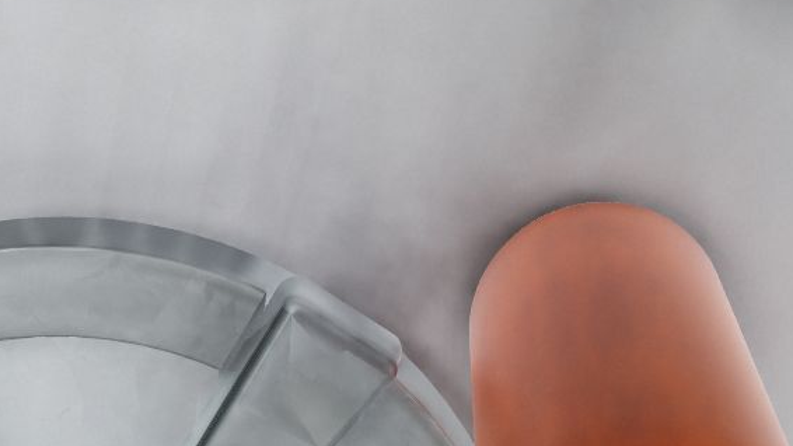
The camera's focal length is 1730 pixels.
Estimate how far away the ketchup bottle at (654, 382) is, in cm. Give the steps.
Actual size ≈ 3.2 cm
Opposite edges: (473, 412), (754, 367)
Apparent size = √((754 - 473)² + (412 - 367)²) = 285 px
Depth = focal length × actual size / apparent size = 1730 × 3.2 / 285 = 19.4 cm
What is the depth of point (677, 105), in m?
0.234
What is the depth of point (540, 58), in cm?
23.2
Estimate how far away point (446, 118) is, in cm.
23.5
